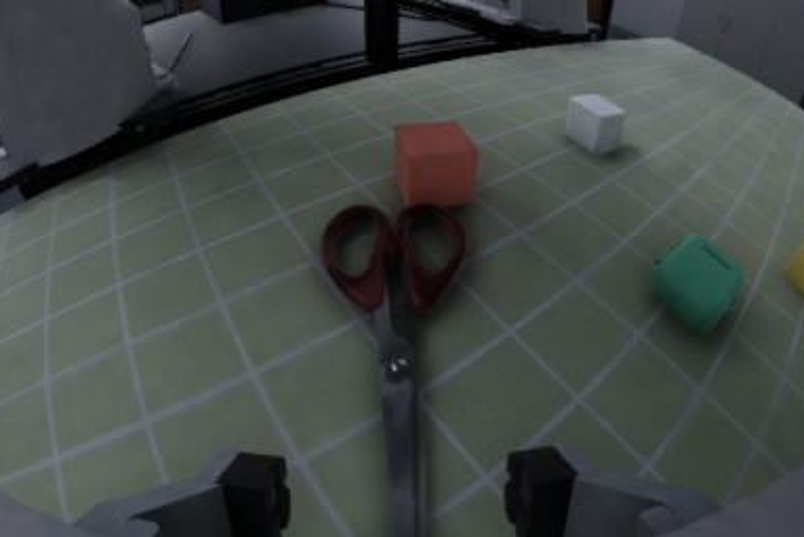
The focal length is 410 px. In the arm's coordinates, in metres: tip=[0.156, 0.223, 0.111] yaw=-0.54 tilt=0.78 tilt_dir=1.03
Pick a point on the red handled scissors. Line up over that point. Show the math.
Red handled scissors: pixel (432, 289)
Going straight down, the gripper lands at: (396, 506)
Gap right in the picture ≈ 0.016 m
Gap up in the picture ≈ 0.082 m
Picture right, in the arm's axes = (cos(yaw), sin(yaw)) = (cos(-0.54), sin(-0.54)) = (0.858, -0.514)
Picture up, in the arm's axes = (-sin(yaw), cos(yaw)) = (0.514, 0.858)
Move = gap right × picture right + gap up × picture up = 0.016 × (0.858, -0.514) + 0.082 × (0.514, 0.858) = (0.056, 0.062) m
New position = tip + move = (0.156, 0.223) + (0.056, 0.062) = (0.212, 0.285) m
Length of the move = √(0.056² + 0.062²) = 0.084 m
Lined up already (within 0.02 m)? 0.084 ≥ 0.02, so no
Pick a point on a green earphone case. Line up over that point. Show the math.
Green earphone case: pixel (712, 276)
Going straight down, the gripper lands at: (396, 506)
Gap right in the picture ≈ 0.149 m
Gap up in the picture ≈ 0.073 m
Picture right, in the arm's axes = (cos(yaw), sin(yaw)) = (cos(-0.54), sin(-0.54)) = (0.858, -0.514)
Picture up, in the arm's axes = (-sin(yaw), cos(yaw)) = (0.514, 0.858)
Move = gap right × picture right + gap up × picture up = 0.149 × (0.858, -0.514) + 0.073 × (0.514, 0.858) = (0.165, -0.014) m
New position = tip + move = (0.156, 0.223) + (0.165, -0.014) = (0.321, 0.209) m
Length of the move = √(0.165² + (-0.014)²) = 0.166 m
Lined up already (within 0.02 m)? 0.166 ≥ 0.02, so no
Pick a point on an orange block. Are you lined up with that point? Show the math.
Orange block: pixel (434, 152)
Going straight down, the gripper lands at: (396, 506)
Gap right in the picture ≈ 0.021 m
Gap up in the picture ≈ 0.144 m
Picture right, in the arm's axes = (cos(yaw), sin(yaw)) = (cos(-0.54), sin(-0.54)) = (0.858, -0.514)
Picture up, in the arm's axes = (-sin(yaw), cos(yaw)) = (0.514, 0.858)
Move = gap right × picture right + gap up × picture up = 0.021 × (0.858, -0.514) + 0.144 × (0.514, 0.858) = (0.092, 0.113) m
New position = tip + move = (0.156, 0.223) + (0.092, 0.113) = (0.248, 0.336) m
Length of the move = √(0.092² + 0.113²) = 0.146 m
Lined up (within 0.02 m)? 0.146 ≥ 0.02, so no
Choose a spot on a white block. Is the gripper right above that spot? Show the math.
White block: pixel (586, 123)
Going straight down, the gripper lands at: (396, 506)
Gap right in the picture ≈ 0.136 m
Gap up in the picture ≈ 0.215 m
Picture right, in the arm's axes = (cos(yaw), sin(yaw)) = (cos(-0.54), sin(-0.54)) = (0.858, -0.514)
Picture up, in the arm's axes = (-sin(yaw), cos(yaw)) = (0.514, 0.858)
Move = gap right × picture right + gap up × picture up = 0.136 × (0.858, -0.514) + 0.215 × (0.514, 0.858) = (0.227, 0.115) m
New position = tip + move = (0.156, 0.223) + (0.227, 0.115) = (0.383, 0.338) m
Length of the move = √(0.227² + 0.115²) = 0.254 m
Lined up (within 0.02 m)? 0.254 ≥ 0.02, so no
